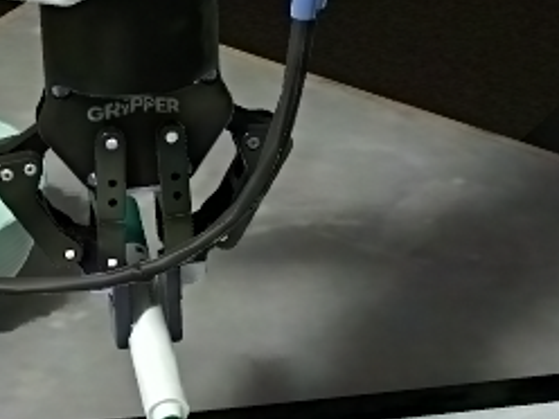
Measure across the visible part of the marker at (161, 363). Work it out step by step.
Physical span ≈ 1.9 cm
Edges: (135, 371), (177, 360)
Apparent span = √((177 - 135)² + (371 - 360)²) = 43 px
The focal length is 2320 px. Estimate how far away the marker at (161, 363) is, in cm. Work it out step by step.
Distance from the camera = focal length × physical span / apparent span = 2320 × 1.9 / 43 = 102.5 cm
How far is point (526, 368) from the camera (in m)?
1.200
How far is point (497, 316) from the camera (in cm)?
124.1
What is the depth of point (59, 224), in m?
1.007
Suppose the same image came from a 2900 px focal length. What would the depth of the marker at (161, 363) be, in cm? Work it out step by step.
Distance from the camera = focal length × physical span / apparent span = 2900 × 1.9 / 43 = 128.1 cm
